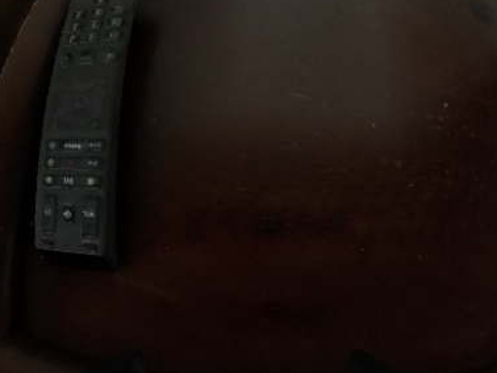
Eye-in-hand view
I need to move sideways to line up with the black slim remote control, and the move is 94mm left.
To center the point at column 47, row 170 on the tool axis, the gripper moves 104mm left and 60mm up.
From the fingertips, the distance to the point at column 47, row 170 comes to 132mm.
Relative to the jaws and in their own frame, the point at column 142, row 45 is 67mm left, 136mm up and 103mm forward.
